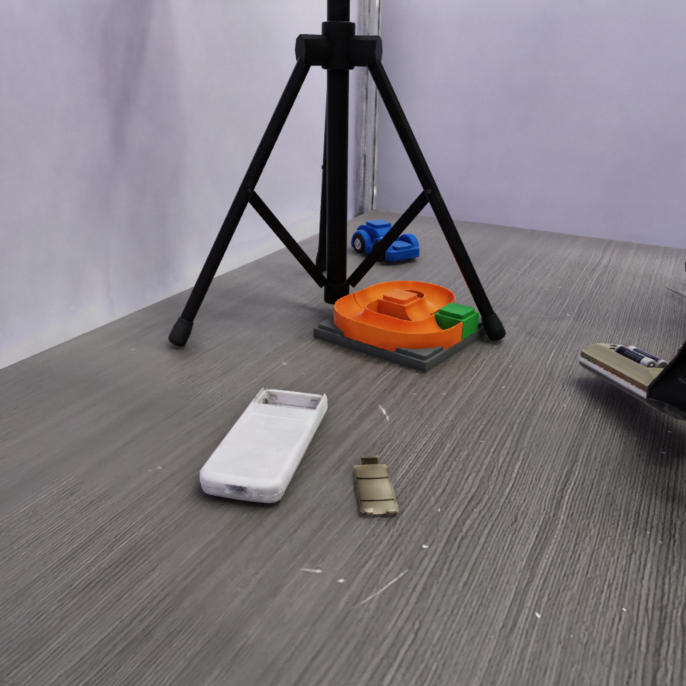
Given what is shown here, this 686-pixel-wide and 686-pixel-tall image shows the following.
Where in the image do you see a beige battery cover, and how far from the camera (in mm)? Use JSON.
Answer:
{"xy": [370, 475], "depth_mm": 463}

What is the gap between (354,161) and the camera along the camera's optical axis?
1.238 m

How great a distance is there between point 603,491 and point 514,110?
0.813 metres

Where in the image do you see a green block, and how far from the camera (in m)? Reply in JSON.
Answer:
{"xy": [455, 317], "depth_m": 0.656}

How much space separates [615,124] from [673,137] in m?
0.083

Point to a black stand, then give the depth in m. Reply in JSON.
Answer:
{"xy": [340, 58], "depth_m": 0.627}

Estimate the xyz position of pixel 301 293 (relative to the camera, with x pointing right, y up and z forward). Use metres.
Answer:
(-0.048, 0.057, 0.807)

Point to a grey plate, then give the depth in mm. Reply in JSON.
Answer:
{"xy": [399, 357], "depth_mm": 626}

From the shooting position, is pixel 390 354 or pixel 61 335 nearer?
pixel 390 354

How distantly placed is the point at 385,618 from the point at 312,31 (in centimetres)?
90.8

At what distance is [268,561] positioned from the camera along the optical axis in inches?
15.25

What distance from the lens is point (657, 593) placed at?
369 mm

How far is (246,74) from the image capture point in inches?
35.67

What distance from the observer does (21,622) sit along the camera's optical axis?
344 millimetres

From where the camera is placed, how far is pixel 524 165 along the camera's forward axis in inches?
44.66

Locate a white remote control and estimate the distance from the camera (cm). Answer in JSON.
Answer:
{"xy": [269, 427], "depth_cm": 48.8}

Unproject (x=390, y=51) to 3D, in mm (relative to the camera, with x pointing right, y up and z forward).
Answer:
(79, 487, 1166)

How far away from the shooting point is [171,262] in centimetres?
84.2

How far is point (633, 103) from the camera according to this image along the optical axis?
1035mm

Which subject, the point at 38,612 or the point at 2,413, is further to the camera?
the point at 2,413

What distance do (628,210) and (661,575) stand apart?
2.715 feet

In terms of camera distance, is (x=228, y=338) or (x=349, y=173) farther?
(x=349, y=173)
